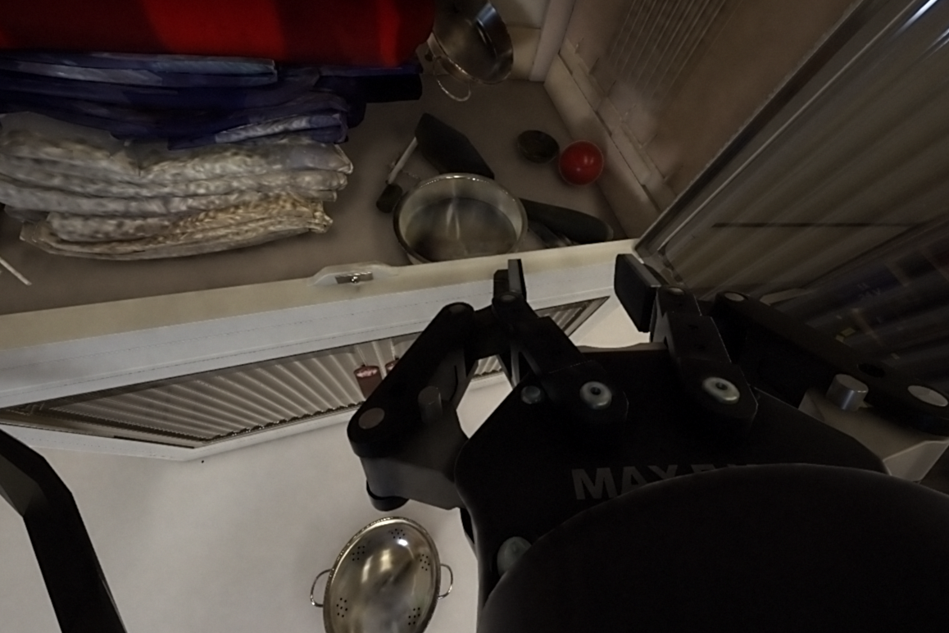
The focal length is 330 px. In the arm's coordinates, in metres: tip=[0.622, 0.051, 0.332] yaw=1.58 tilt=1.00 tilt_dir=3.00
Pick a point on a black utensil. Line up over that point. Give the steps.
Black utensil: at (454, 154)
Spot straight below the gripper: (475, 405)
Gap right in the image ≈ -0.057 m
Gap up in the image ≈ 0.143 m
Image right, in the arm's axes = (cos(yaw), sin(yaw)) = (cos(1.58), sin(1.58)) = (-0.009, 1.000)
Image up, in the arm's axes = (-sin(yaw), cos(yaw)) = (-1.000, -0.009)
Move = gap right · image right + gap up · image up = -0.057 · (-0.009, 1.000) + 0.143 · (-1.000, -0.009) = (-0.142, -0.058) m
New position = tip + move = (0.622, 0.051) + (-0.142, -0.058) = (0.480, -0.007) m
Length of the move = √((-0.142)² + (-0.058)²) = 0.153 m
Lined up before the move (within 0.02 m)? 0.153 ≥ 0.02, so no
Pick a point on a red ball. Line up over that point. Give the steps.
Red ball: at (580, 157)
Spot straight below the gripper: (475, 405)
Gap right in the image ≈ 0.049 m
Gap up in the image ≈ 0.144 m
Image right, in the arm's axes = (cos(yaw), sin(yaw)) = (cos(1.58), sin(1.58)) = (-0.009, 1.000)
Image up, in the arm's axes = (-sin(yaw), cos(yaw)) = (-1.000, -0.009)
Move = gap right · image right + gap up · image up = 0.049 · (-0.009, 1.000) + 0.144 · (-1.000, -0.009) = (-0.144, 0.048) m
New position = tip + move = (0.622, 0.051) + (-0.144, 0.048) = (0.478, 0.099) m
Length of the move = √((-0.144)² + 0.048²) = 0.152 m
Lined up before the move (within 0.02 m)? 0.152 ≥ 0.02, so no
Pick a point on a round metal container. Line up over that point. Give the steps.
Round metal container: at (458, 35)
Spot straight below the gripper: (475, 405)
Gap right in the image ≈ -0.060 m
Gap up in the image ≈ 0.241 m
Image right, in the arm's axes = (cos(yaw), sin(yaw)) = (cos(1.58), sin(1.58)) = (-0.009, 1.000)
Image up, in the arm's axes = (-sin(yaw), cos(yaw)) = (-1.000, -0.009)
Move = gap right · image right + gap up · image up = -0.060 · (-0.009, 1.000) + 0.241 · (-1.000, -0.009) = (-0.240, -0.062) m
New position = tip + move = (0.622, 0.051) + (-0.240, -0.062) = (0.382, -0.011) m
Length of the move = √((-0.240)² + (-0.062)²) = 0.248 m
Lined up before the move (within 0.02 m)? 0.248 ≥ 0.02, so no
